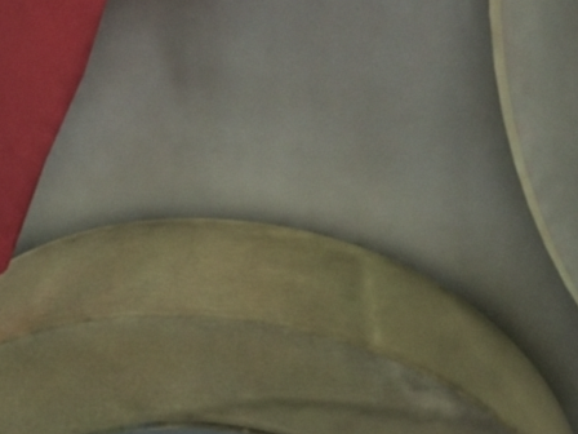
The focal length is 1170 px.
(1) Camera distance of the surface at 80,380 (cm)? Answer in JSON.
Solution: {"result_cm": 14.9}
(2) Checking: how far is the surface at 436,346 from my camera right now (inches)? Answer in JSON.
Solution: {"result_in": 6.0}
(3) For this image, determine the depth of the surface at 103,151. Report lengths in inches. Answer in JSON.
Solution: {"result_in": 6.2}
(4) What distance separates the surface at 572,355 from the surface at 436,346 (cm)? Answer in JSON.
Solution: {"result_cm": 3.0}
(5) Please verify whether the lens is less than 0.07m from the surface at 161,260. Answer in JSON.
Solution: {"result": false}
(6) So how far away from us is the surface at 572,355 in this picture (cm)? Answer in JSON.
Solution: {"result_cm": 17.2}
